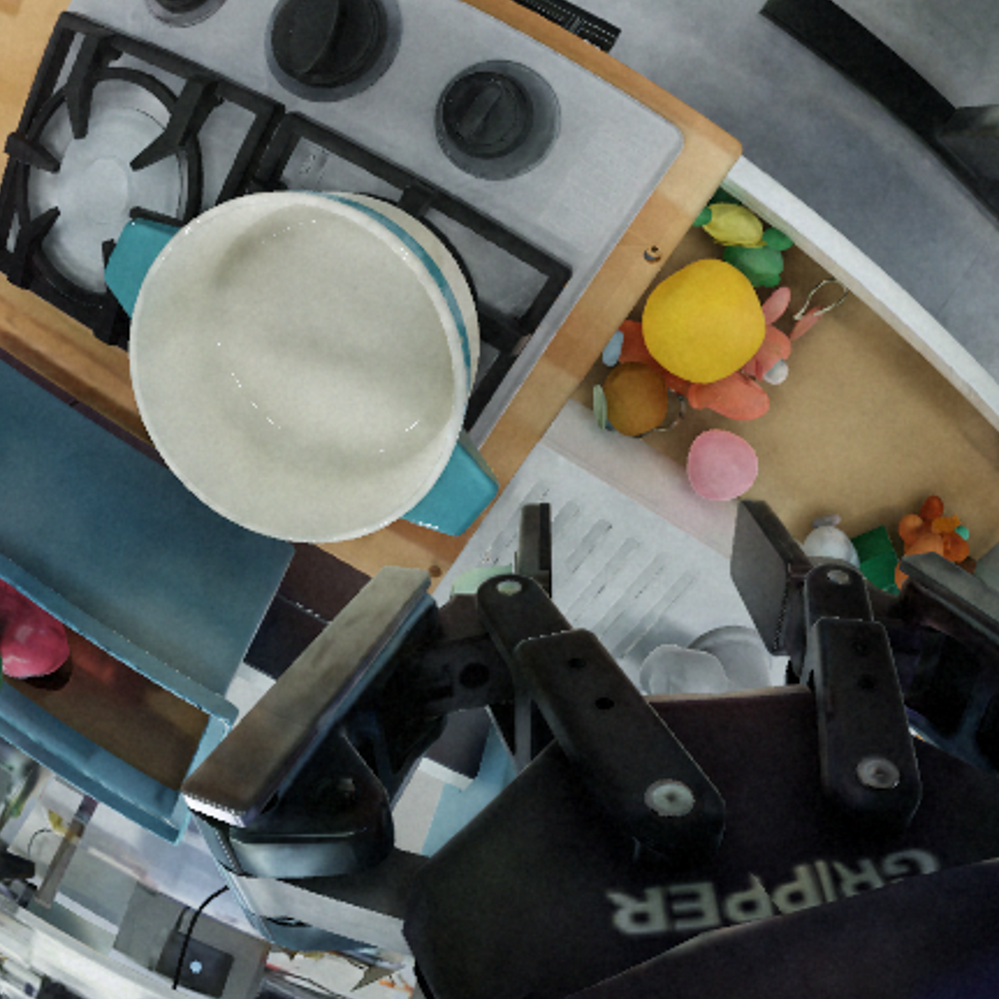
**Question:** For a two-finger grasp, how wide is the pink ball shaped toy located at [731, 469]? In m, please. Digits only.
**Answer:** 0.040

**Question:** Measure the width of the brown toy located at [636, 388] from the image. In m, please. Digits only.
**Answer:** 0.041

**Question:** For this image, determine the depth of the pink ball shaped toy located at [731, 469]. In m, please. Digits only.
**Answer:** 0.374

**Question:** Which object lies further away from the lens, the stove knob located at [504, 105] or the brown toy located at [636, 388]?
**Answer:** brown toy

